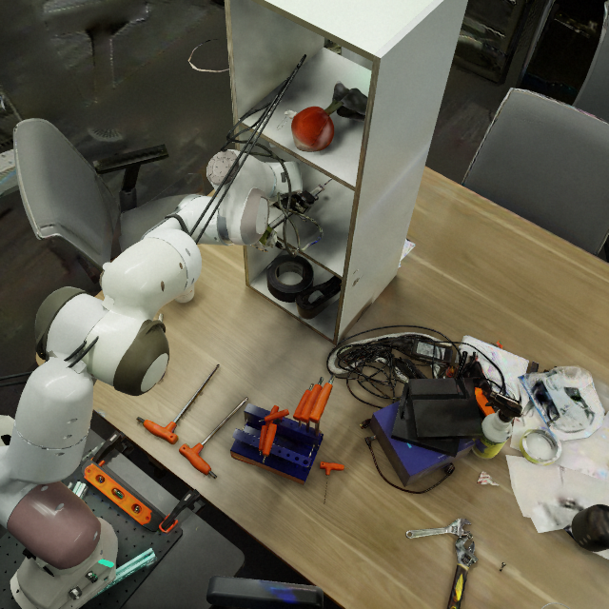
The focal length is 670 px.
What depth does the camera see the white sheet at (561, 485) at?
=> approx. 1.60m
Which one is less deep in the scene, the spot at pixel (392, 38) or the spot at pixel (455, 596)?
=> the spot at pixel (392, 38)
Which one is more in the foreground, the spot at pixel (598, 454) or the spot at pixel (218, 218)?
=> the spot at pixel (218, 218)
